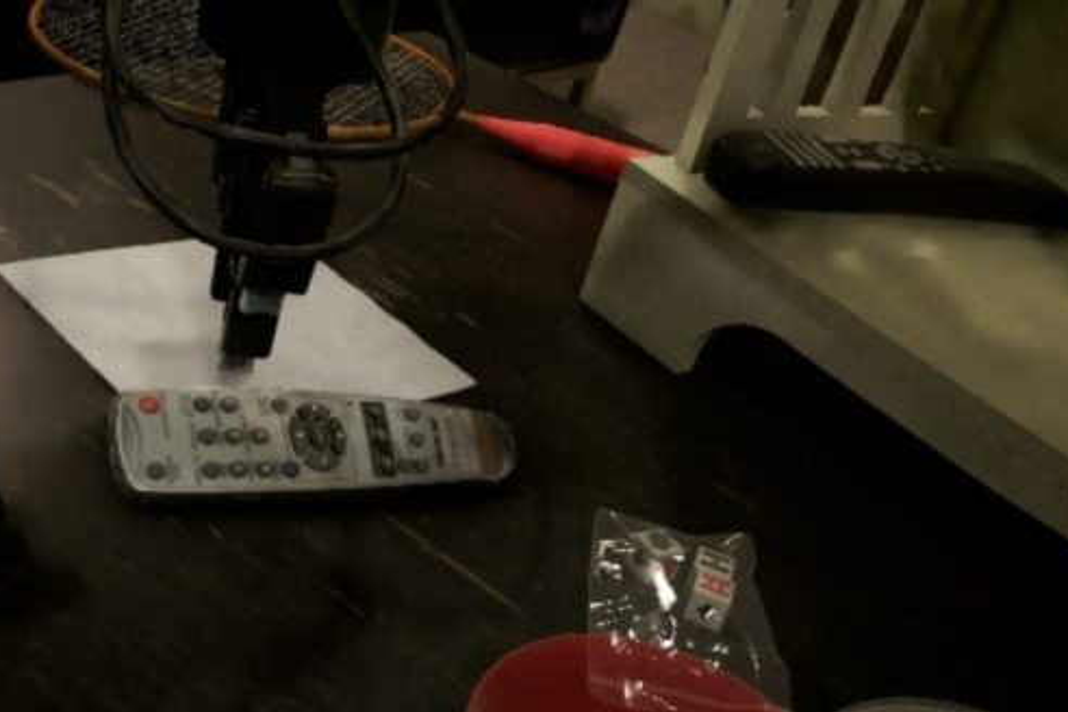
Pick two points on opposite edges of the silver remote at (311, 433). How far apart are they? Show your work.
Actual span ≈ 4.7 cm
Edge pixels: (311, 390), (311, 501)
Span in the image = 501 − 390 = 111 px
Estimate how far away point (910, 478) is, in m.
0.723
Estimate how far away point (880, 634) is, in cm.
59.9
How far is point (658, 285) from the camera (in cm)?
75.5
